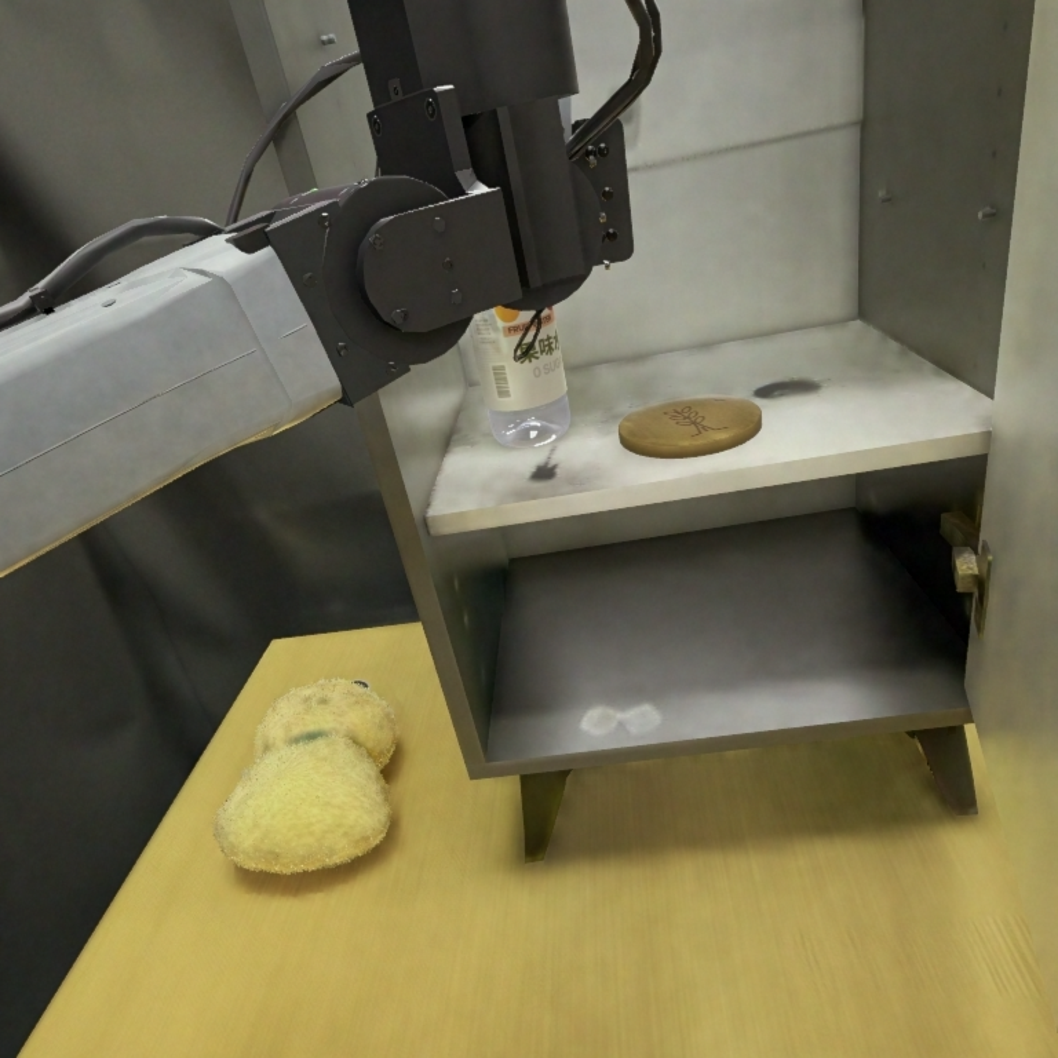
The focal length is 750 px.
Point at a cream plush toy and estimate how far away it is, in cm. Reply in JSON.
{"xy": [310, 810], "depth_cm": 61.8}
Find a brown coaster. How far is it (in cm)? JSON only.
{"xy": [722, 427], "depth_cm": 48.9}
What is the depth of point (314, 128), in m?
0.379
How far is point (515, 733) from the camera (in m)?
0.570
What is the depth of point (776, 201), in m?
0.640
